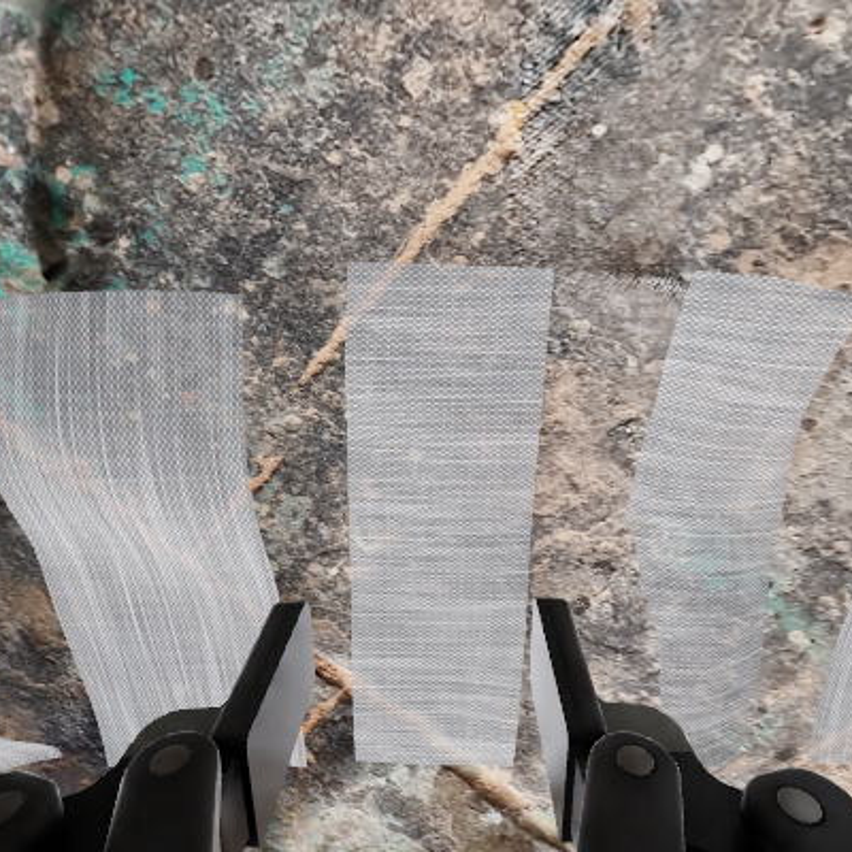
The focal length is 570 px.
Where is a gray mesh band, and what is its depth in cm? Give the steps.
Location: (467, 490)
Edges: (349, 511), (532, 518)
Span in the image = sqrt((532 - 349)**2 + (518 - 511)**2) = 183 px
Actual span ~ 9.9 cm
Distance = focal length * actual span / span in the image = 570 * 9.9 / 183 = 30.8 cm
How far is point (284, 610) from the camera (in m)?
0.114
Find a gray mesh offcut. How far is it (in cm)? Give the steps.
Location: (712, 456)
Edges: (660, 701), (784, 279)
Span in the image = sqrt((784 - 660)**2 + (701 - 279)**2) = 440 px
Actual span ~ 23.0 cm
Distance = focal length * actual span / span in the image = 570 * 23.0 / 440 = 29.8 cm
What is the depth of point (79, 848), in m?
0.071
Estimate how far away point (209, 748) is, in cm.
7.8
